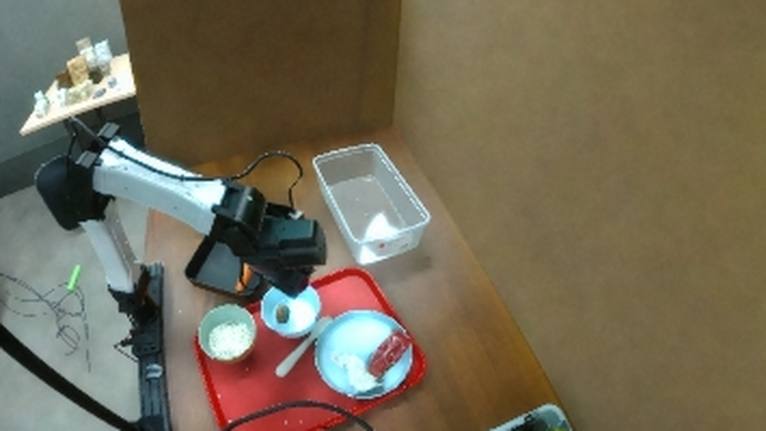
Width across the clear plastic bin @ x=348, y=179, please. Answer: 191 millimetres
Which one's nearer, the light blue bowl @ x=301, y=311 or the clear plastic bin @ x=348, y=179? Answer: The light blue bowl
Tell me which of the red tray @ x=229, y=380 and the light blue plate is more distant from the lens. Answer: The light blue plate
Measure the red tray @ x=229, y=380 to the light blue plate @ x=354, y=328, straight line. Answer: 273 millimetres
